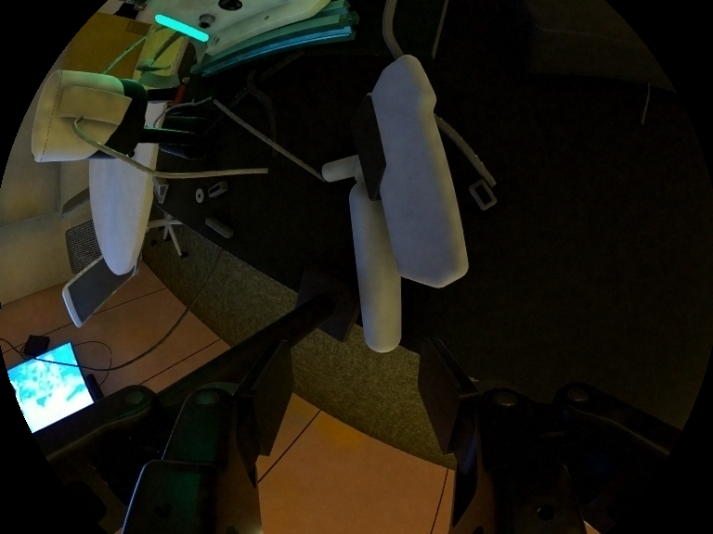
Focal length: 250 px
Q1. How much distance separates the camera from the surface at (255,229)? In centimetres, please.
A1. About 25.0 centimetres from the camera.

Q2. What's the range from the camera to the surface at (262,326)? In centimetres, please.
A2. It's roughly 138.9 centimetres from the lens.

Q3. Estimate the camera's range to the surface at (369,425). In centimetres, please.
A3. Roughly 125.2 centimetres from the viewpoint.

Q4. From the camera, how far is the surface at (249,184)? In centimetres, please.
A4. Depth: 24.1 centimetres.

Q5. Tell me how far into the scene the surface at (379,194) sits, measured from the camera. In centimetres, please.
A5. Roughly 14.3 centimetres from the viewpoint.

